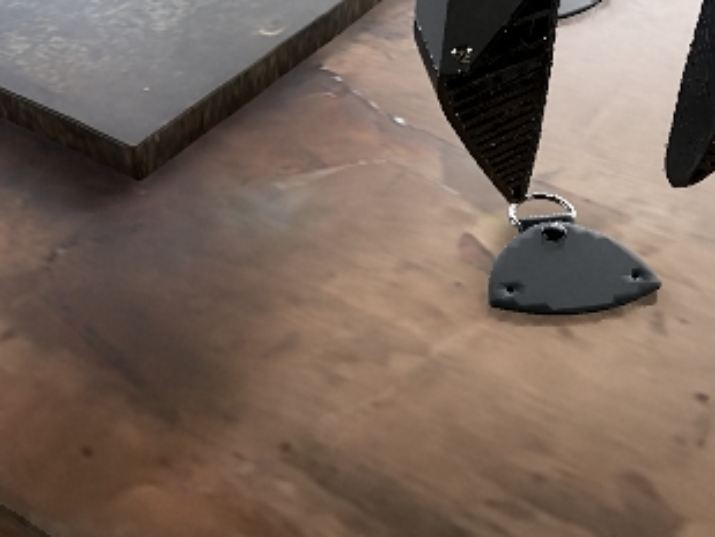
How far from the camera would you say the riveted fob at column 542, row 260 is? 30.0 centimeters
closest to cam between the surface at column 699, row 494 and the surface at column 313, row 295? the surface at column 699, row 494
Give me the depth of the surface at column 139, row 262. 30.3 centimeters
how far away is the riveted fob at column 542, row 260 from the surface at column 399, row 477 9.0 centimeters
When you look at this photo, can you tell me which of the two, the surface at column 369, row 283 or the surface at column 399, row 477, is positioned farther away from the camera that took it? the surface at column 369, row 283
